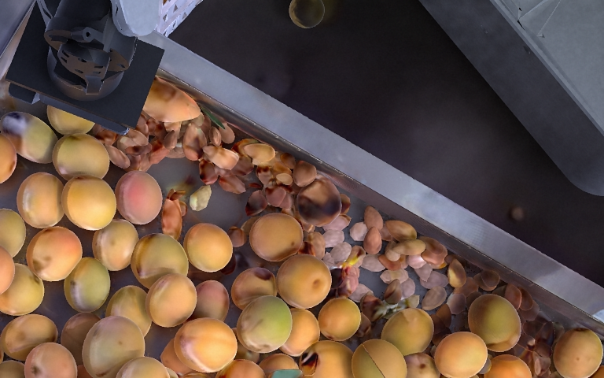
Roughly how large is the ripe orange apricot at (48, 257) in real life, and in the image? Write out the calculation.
Physical size ≈ 4.5 cm
Endpoints: (33, 273), (73, 233)
Size in pixels = √((73 − 33)² + (273 − 233)²) = 57 px
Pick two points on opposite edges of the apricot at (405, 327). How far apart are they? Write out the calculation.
Physical size ≈ 3.7 cm
Endpoints: (391, 316), (428, 344)
Size in pixels = √((428 − 391)² + (344 − 316)²) = 46 px
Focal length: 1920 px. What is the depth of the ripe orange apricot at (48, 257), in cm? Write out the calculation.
Distance from the camera = focal length × physical size ÷ size in pixels = 1920 × 4.5 ÷ 57 = 151.6 cm
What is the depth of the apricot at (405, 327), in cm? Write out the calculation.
Distance from the camera = focal length × physical size ÷ size in pixels = 1920 × 3.7 ÷ 46 = 154.4 cm
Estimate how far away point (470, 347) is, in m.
1.505
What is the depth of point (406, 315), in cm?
152.9
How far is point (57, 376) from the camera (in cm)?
147.2
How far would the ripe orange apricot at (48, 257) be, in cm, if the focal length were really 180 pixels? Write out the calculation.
Distance from the camera = focal length × physical size ÷ size in pixels = 180 × 4.5 ÷ 57 = 14.2 cm
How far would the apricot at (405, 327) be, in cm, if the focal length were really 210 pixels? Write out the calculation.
Distance from the camera = focal length × physical size ÷ size in pixels = 210 × 3.7 ÷ 46 = 16.9 cm
